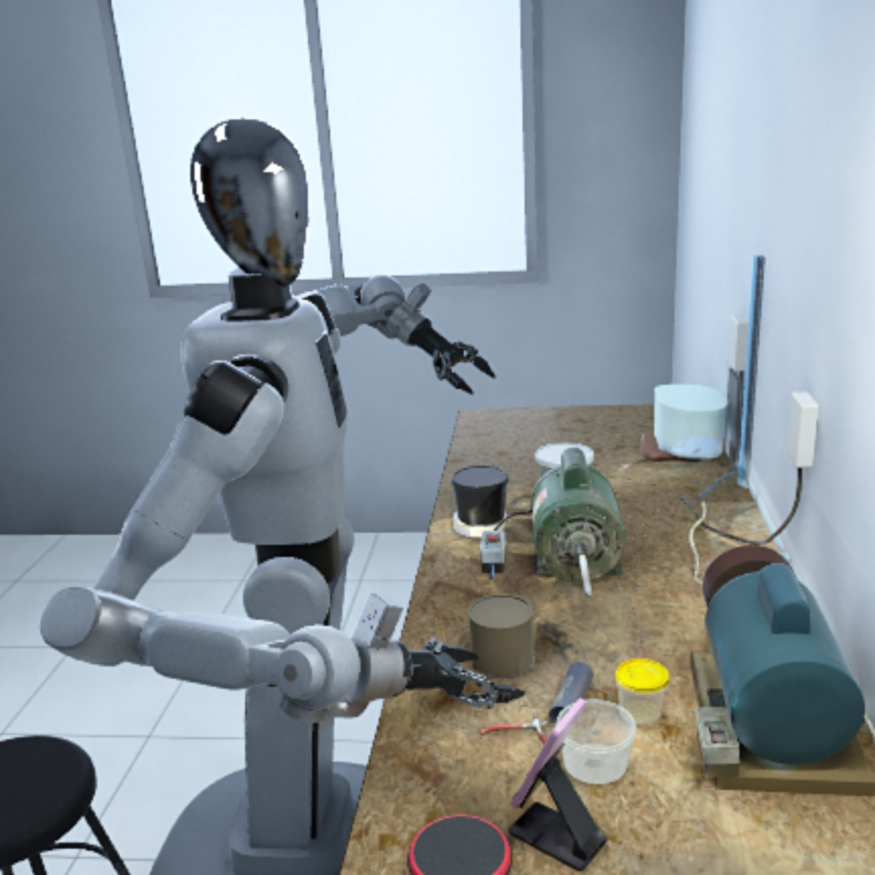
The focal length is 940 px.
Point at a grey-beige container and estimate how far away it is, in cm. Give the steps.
Pixel: (501, 659)
Endpoints: (499, 593), (503, 678)
Size in the image = √((503 − 499)² + (678 − 593)²) = 85 px
Real size ≈ 14.0 cm
Depth = focal length × real size ÷ size in the image = 940 × 14.0 ÷ 85 = 154.8 cm
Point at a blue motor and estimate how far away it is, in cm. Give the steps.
Pixel: (746, 620)
Endpoints: (727, 581), (817, 761)
Size in the image = √((817 − 727)² + (761 − 581)²) = 201 px
Real size ≈ 27.7 cm
Depth = focal length × real size ÷ size in the image = 940 × 27.7 ÷ 201 = 129.5 cm
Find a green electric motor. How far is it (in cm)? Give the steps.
Pixel: (558, 527)
Endpoints: (533, 517), (617, 511)
Size in the image = √((617 − 533)² + (517 − 511)²) = 84 px
Real size ≈ 15.8 cm
Depth = focal length × real size ÷ size in the image = 940 × 15.8 ÷ 84 = 176.8 cm
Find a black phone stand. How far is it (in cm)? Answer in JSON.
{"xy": [574, 827], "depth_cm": 114.3}
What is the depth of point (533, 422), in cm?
261.9
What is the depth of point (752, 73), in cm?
202.1
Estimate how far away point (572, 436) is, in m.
2.498
